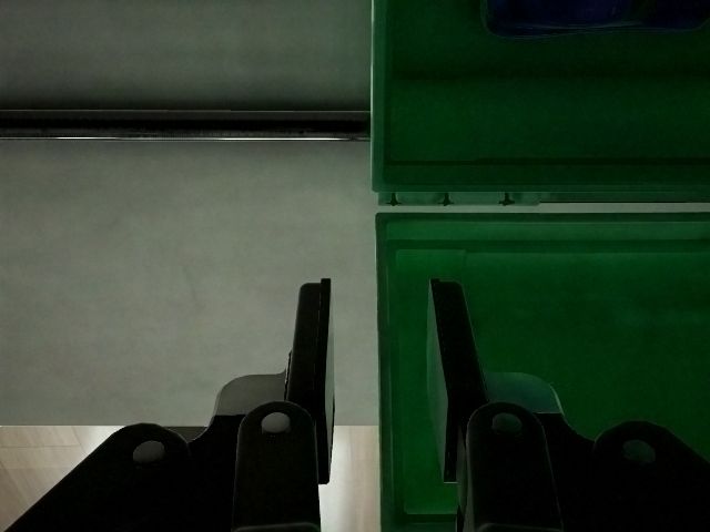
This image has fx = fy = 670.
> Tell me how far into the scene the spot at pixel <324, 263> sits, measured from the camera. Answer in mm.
253 millimeters
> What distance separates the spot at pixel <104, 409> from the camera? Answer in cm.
30.5 centimeters
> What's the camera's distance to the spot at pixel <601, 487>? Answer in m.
0.098 meters
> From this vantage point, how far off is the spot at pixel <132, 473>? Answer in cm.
9.5 centimeters
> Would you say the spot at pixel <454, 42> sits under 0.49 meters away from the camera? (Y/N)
Y
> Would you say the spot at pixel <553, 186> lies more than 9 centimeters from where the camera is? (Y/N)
Y
